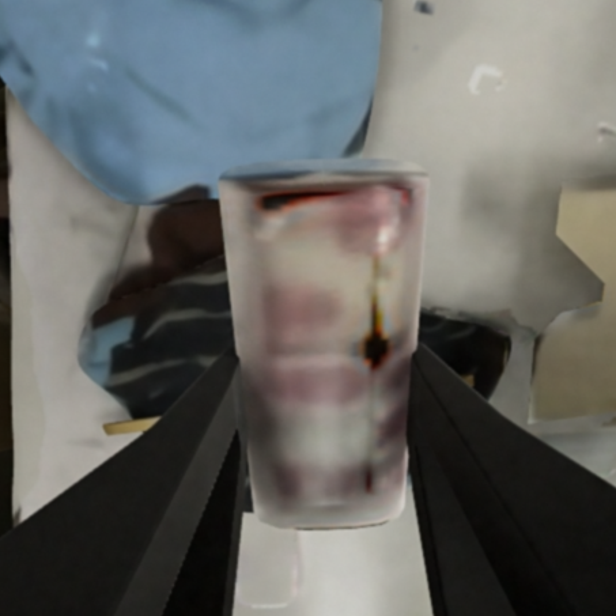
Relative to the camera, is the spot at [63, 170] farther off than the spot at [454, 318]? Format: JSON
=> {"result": false}
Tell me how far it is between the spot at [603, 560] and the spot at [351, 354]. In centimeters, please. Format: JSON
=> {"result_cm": 5.3}
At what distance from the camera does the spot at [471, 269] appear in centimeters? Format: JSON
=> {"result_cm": 23.0}
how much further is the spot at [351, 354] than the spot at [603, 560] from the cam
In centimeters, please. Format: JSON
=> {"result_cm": 4.9}
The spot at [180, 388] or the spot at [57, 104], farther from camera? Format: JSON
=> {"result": "spot at [180, 388]"}
